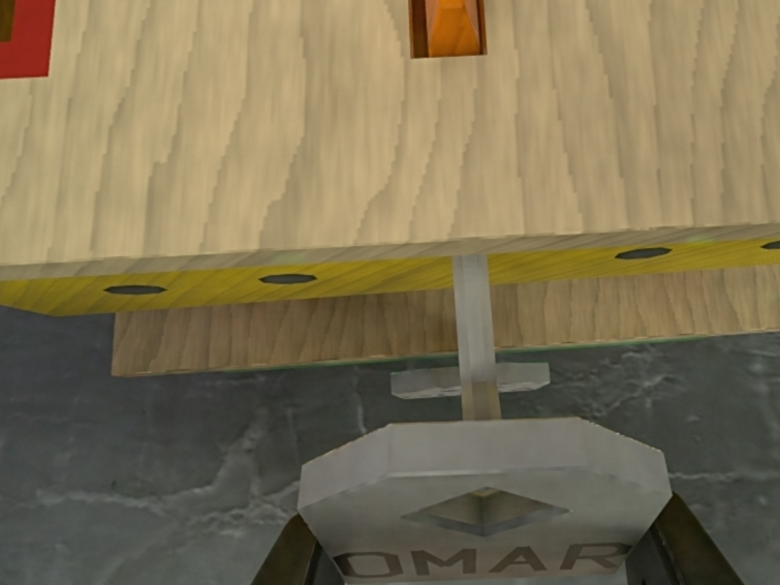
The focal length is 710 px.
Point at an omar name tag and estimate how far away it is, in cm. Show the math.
Position in the image: (535, 510)
Opposite edges: (297, 506), (671, 492)
Span in pixels = sqrt((671 - 297)^2 + (506 - 492)^2) = 374 px
True span: about 3.7 cm
Depth = focal length * true span / span in pixels = 710 * 3.7 / 374 = 7.0 cm
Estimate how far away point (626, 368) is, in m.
0.246
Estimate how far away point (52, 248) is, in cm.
6.3
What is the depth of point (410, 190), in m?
0.065
